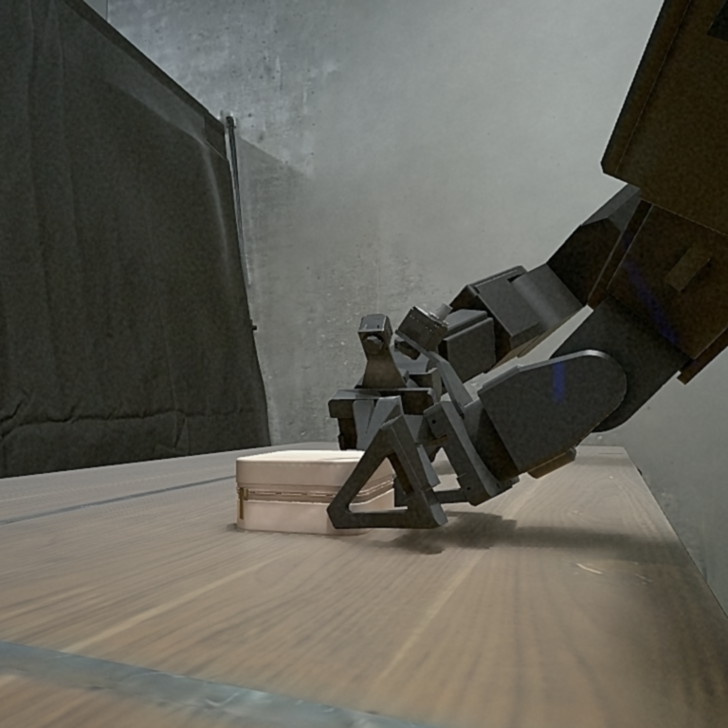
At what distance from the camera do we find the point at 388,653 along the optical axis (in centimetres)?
21.0

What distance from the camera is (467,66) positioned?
58.80 inches

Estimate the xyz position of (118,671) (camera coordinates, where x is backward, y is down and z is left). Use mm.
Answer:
(-197, 98, 78)

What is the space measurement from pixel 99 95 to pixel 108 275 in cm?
35.9

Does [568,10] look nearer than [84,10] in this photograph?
No

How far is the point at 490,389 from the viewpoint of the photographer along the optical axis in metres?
0.379

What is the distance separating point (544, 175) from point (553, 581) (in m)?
1.274

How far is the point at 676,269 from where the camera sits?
28.7 cm

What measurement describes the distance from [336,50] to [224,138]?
376 mm

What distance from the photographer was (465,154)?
1480 millimetres

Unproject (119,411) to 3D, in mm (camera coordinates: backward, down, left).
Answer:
(-1087, 84, 430)

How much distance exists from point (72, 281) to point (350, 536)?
33.37 inches

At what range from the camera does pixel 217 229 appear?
151.8 cm

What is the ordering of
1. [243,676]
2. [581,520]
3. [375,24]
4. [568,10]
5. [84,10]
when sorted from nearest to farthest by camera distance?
[243,676]
[581,520]
[84,10]
[568,10]
[375,24]

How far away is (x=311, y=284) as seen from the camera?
161.0 centimetres

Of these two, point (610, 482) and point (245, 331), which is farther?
point (245, 331)

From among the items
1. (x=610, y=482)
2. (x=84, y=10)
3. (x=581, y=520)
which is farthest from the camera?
(x=84, y=10)

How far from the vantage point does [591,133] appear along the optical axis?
1376 millimetres

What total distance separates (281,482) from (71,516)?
193mm

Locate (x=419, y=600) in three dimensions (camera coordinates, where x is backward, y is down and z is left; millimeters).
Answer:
(-268, 103, -24)

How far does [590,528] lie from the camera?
1.394 feet

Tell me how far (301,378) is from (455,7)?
0.996 m
